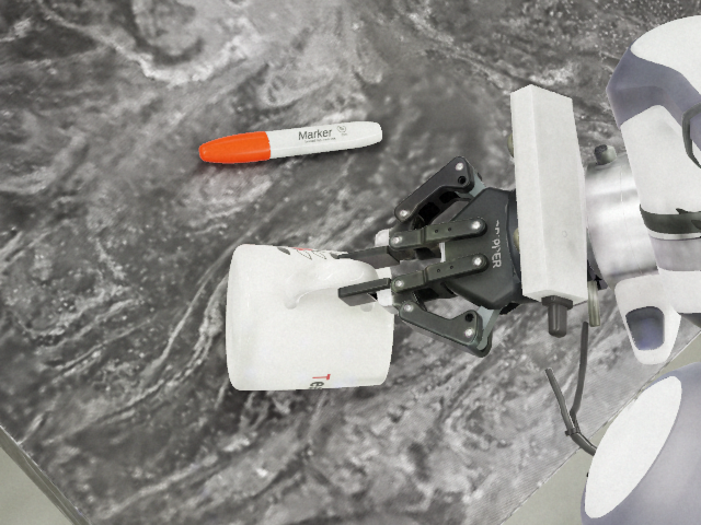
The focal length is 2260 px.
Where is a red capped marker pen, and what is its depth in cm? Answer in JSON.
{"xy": [296, 136], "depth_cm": 165.0}
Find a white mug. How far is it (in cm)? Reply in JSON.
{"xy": [297, 293], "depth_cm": 148.8}
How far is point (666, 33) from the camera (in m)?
1.27
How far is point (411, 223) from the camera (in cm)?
147.5
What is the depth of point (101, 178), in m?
1.62
